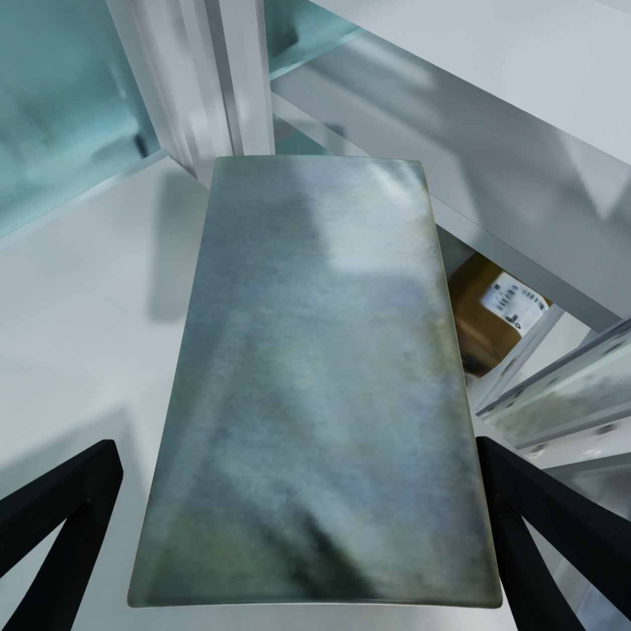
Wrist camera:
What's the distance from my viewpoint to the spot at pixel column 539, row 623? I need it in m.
0.081 m
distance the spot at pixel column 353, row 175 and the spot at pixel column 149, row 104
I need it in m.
0.218 m
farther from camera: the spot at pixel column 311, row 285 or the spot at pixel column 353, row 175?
The spot at pixel column 353, row 175
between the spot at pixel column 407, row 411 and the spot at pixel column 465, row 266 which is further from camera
The spot at pixel column 465, row 266
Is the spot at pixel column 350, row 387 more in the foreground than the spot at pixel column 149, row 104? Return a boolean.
True
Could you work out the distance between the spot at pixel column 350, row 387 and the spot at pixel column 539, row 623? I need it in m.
0.064 m
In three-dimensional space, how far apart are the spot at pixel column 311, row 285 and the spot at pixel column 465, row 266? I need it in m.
0.541 m
